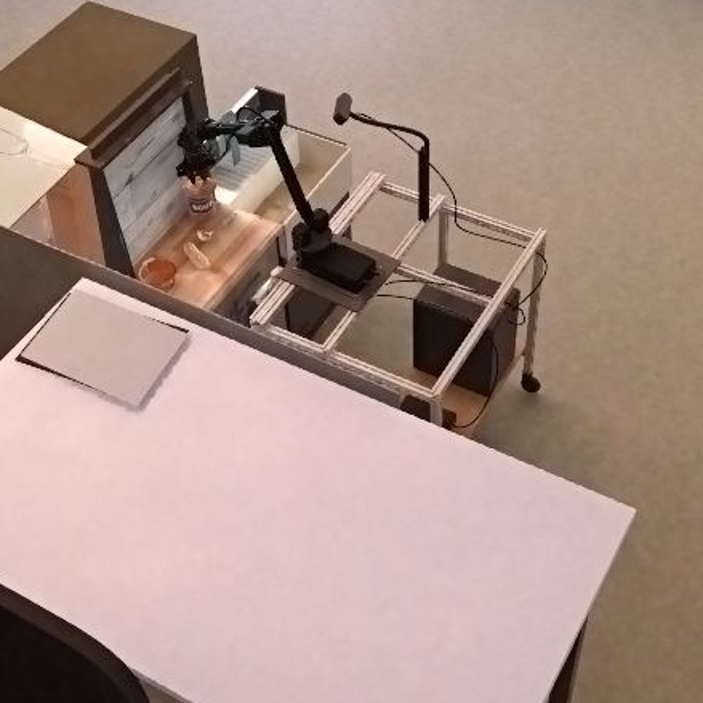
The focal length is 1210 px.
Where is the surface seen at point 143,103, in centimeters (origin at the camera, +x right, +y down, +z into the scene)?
(-47.1, -56.3, 272.0)

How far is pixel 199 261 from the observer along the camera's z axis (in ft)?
9.538

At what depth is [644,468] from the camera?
123.77 inches

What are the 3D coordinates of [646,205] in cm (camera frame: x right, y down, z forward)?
(92.4, -45.8, 379.3)

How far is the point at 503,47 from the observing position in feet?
14.367

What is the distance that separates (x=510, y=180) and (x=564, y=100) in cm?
46.7

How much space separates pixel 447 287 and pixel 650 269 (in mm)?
1049

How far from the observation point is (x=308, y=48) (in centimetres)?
442.3

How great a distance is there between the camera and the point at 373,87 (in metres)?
4.253

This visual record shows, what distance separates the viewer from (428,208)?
2.904 metres

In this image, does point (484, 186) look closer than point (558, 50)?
Yes

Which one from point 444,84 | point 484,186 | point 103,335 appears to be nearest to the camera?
point 103,335

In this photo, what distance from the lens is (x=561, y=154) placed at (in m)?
3.972

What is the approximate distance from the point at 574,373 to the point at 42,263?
4.819 ft

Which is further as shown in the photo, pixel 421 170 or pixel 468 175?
pixel 468 175

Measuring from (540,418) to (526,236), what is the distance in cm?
58.5

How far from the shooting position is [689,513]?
10.007 feet
